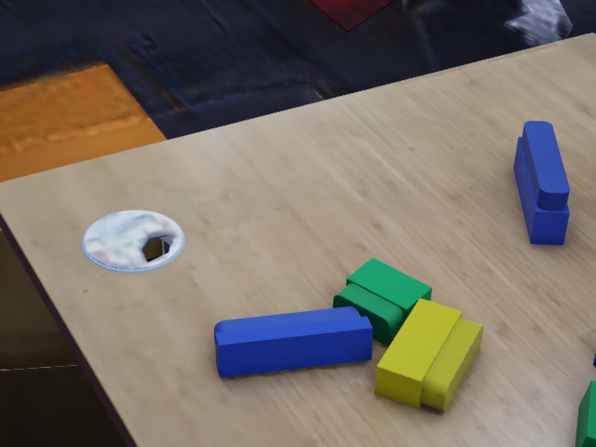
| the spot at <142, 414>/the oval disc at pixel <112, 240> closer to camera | the spot at <142, 414> |
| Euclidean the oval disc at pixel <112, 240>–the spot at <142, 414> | 8.9 in |
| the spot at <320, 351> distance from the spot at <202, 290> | 5.6 in |
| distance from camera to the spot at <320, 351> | 41.3 in |
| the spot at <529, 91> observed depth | 56.3 in |
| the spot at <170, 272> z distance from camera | 45.4 in |
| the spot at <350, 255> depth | 46.5 in |
